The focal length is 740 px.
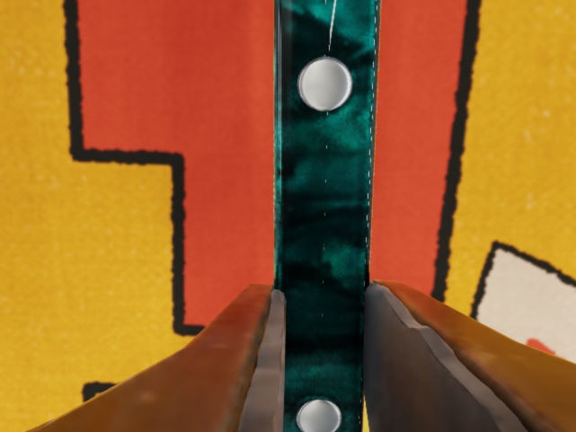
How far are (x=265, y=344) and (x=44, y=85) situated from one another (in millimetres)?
86

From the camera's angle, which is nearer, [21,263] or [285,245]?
[285,245]

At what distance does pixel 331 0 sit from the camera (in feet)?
0.278

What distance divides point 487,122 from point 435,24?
20mm

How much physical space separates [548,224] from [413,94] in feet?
0.117

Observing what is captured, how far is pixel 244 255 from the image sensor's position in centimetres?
14.5

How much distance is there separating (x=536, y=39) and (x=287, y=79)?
0.202 feet

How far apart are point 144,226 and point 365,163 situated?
6.4cm

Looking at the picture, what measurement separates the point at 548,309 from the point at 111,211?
0.285 feet

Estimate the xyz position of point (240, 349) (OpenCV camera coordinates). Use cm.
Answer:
(-0.4, 1.1, 6.2)

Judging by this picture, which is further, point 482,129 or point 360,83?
point 482,129

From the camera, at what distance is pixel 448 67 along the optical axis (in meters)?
0.131

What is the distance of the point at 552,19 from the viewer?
12.8cm

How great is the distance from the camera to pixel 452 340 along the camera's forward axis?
6.3 cm

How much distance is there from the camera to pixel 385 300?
83 mm

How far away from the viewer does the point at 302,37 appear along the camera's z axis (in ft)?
0.283

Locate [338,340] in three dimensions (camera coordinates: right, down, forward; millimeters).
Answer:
(7, 17, 100)

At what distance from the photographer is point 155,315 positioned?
149 millimetres

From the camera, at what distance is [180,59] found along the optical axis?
133 mm

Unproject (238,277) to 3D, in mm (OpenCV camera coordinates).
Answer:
(-10, 12, 146)

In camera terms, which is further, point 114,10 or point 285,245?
point 114,10
